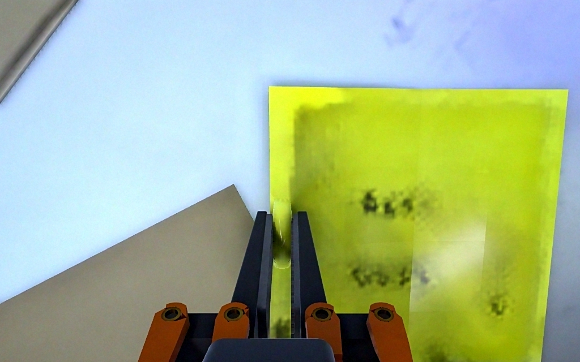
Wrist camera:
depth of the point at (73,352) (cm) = 23
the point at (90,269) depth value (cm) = 22
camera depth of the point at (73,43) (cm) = 21
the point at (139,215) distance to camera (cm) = 22
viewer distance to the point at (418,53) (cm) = 22
